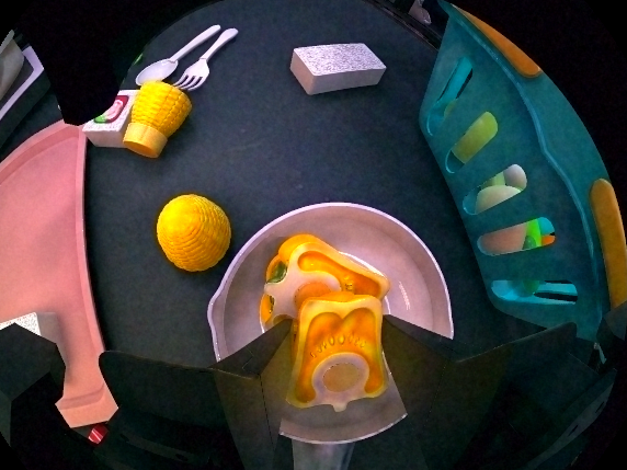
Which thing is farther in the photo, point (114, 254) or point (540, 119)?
point (114, 254)

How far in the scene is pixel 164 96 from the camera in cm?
11.1

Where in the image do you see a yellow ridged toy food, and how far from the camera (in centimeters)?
(191, 219), 9.5 centimeters

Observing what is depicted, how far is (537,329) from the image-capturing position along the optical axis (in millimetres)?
167

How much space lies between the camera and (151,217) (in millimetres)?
126

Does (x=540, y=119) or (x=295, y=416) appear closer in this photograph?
(x=540, y=119)

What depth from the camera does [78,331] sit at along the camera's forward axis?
0.096m

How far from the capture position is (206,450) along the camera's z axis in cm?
3.0

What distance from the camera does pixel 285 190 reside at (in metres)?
0.146

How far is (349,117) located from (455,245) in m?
0.122

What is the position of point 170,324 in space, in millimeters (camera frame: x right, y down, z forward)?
(-77, 48, 114)

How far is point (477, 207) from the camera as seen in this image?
0.502ft

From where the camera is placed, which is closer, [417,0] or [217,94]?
[217,94]

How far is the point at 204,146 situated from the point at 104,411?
0.175 metres

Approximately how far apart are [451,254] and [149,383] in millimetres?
180

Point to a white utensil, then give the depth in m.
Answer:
(169, 66), 0.152 m

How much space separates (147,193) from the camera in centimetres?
12.8

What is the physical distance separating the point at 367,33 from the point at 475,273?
268 millimetres

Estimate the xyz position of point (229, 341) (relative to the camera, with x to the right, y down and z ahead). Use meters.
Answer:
(-0.039, 0.050, 0.106)
